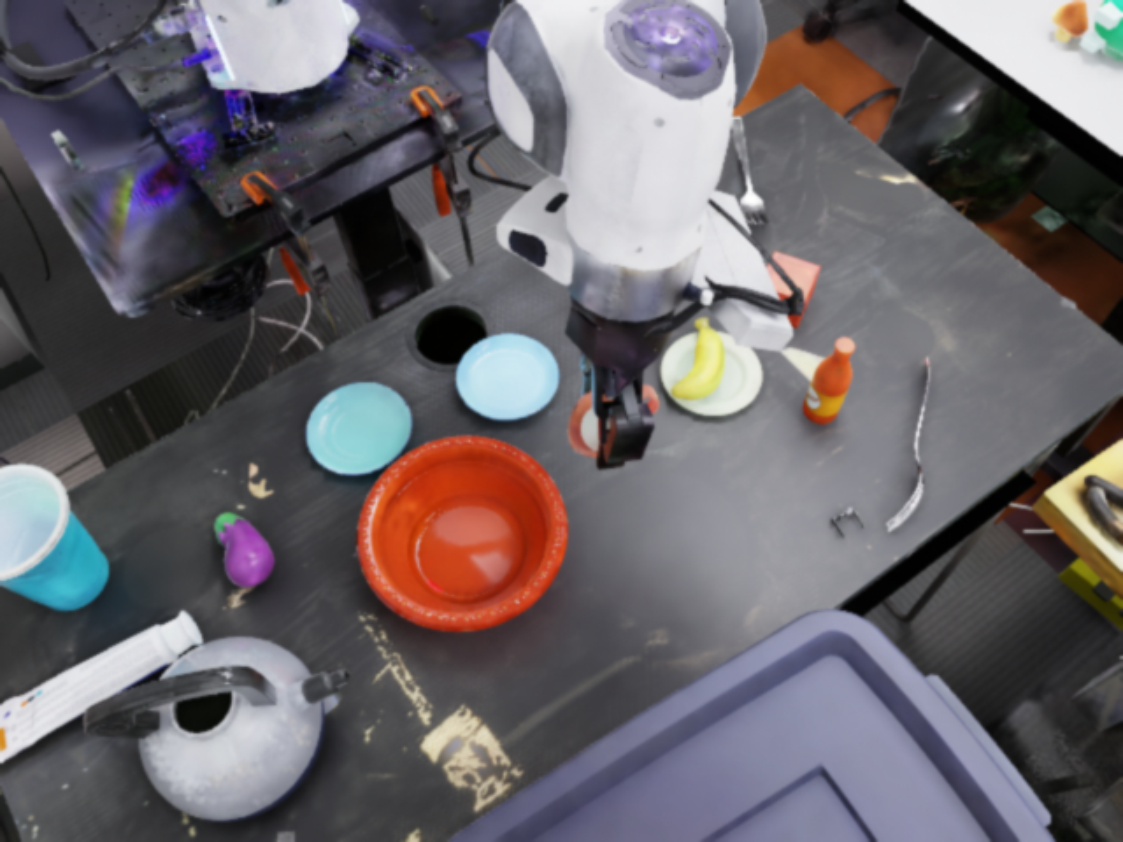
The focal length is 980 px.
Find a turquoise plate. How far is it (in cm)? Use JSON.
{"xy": [379, 414], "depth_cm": 94.1}
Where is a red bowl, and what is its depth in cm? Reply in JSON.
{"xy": [500, 539], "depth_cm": 87.6}
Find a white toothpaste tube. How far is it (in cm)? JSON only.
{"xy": [141, 655], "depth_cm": 80.0}
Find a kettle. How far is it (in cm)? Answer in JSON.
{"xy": [225, 709], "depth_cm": 80.3}
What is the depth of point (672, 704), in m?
0.675
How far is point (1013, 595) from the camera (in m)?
1.612
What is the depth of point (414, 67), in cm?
114.9
